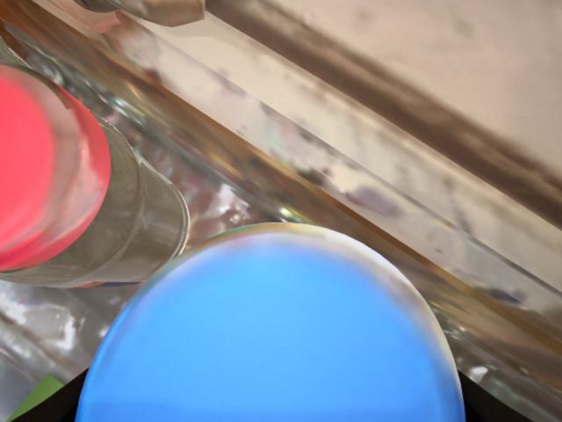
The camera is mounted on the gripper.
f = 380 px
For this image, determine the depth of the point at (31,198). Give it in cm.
Approximately 11.2 cm
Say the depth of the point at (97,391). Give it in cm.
Approximately 6.4 cm
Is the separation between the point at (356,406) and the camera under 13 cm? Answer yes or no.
Yes
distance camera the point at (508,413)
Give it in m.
Approximately 0.068 m
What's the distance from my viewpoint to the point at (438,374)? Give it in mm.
Approximately 66 mm
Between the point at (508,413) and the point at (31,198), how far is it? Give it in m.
Approximately 0.130 m
